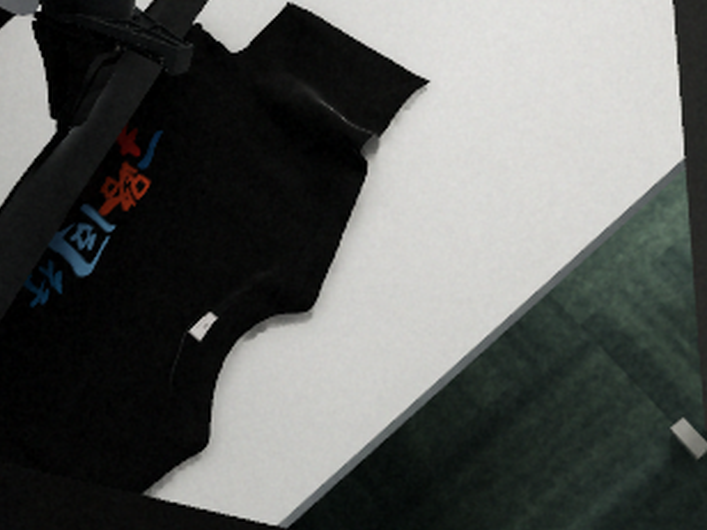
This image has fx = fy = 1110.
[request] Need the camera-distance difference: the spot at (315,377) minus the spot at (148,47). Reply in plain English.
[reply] The depth gap between the spot at (148,47) and the farther spot at (315,377) is 0.200 meters.
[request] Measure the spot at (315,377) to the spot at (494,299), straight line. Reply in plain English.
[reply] The real-world distance between the spot at (315,377) and the spot at (494,299) is approximately 0.163 meters.
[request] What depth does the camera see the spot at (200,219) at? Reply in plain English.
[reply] The depth of the spot at (200,219) is 1.004 meters.
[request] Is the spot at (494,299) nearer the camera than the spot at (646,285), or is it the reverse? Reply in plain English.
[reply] Between the spot at (494,299) and the spot at (646,285), the one more in the foreground is the spot at (494,299).
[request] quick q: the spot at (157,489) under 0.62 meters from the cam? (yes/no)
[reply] no
